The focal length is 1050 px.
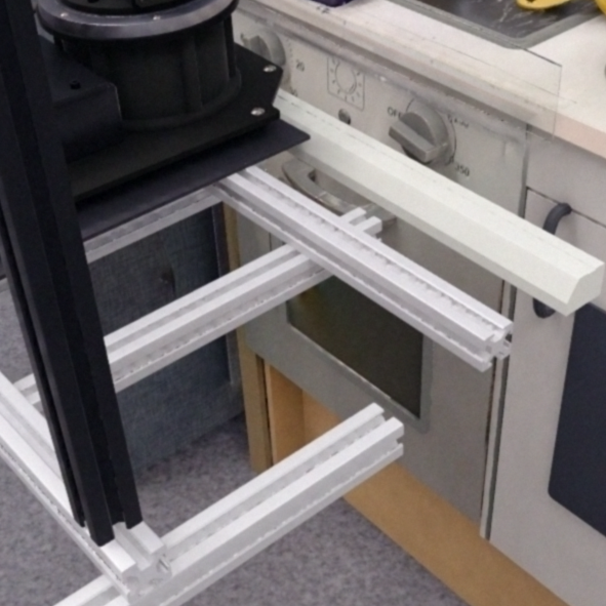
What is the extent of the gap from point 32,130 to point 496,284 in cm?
52.2

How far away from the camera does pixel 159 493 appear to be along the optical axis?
4.161ft

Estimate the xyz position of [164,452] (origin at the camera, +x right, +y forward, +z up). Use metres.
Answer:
(-0.172, 1.302, -0.186)

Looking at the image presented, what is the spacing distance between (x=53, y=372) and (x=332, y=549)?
0.896m

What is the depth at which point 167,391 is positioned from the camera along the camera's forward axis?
4.116 ft

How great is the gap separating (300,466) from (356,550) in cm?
76.6

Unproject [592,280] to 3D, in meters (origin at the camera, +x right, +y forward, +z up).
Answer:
(0.143, 0.519, 0.011)

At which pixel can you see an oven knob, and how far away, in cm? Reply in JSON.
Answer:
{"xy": [417, 126], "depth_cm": 75.0}

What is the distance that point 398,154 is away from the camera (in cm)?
61.1

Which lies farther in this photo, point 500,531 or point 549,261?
point 500,531

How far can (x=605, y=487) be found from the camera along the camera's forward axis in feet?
2.542

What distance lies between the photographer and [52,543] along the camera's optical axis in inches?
47.80

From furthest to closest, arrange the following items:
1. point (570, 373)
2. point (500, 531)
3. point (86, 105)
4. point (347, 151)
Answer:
1. point (500, 531)
2. point (570, 373)
3. point (347, 151)
4. point (86, 105)

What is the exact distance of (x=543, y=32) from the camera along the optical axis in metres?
0.728

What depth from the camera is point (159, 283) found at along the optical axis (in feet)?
3.826

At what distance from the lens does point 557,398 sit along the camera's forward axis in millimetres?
779

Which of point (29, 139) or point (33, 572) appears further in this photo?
point (33, 572)

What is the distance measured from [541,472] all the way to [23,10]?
0.650 metres
